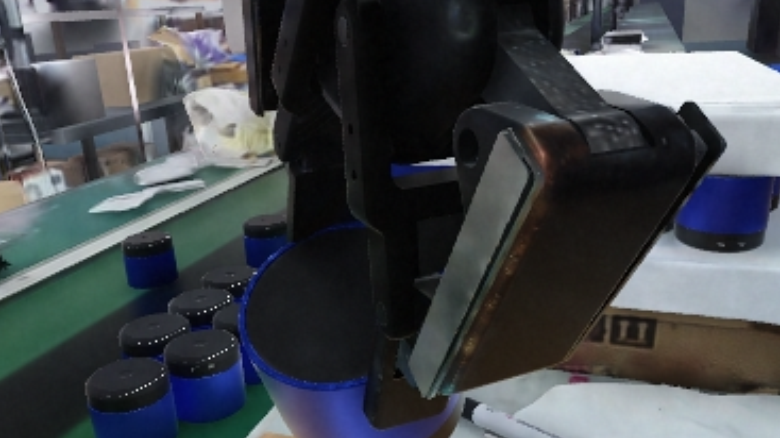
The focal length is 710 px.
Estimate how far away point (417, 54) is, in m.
0.120
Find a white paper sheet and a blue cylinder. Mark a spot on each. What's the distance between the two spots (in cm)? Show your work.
White paper sheet: at (715, 432), depth ≈ 45.8 cm
Blue cylinder: at (738, 228), depth ≈ 48.2 cm
Gap in the image plane ≈ 13.5 cm
Depth gap = 48.2 - 45.8 = 2.4 cm
Straight-line distance = sqrt(gap in the image plane^2 + depth gap^2) = sqrt(13.5^2 + 2.4^2) = 13.7 cm
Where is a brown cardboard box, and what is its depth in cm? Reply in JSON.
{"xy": [715, 341], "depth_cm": 50.2}
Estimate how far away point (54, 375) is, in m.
0.639
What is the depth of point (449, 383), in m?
0.128
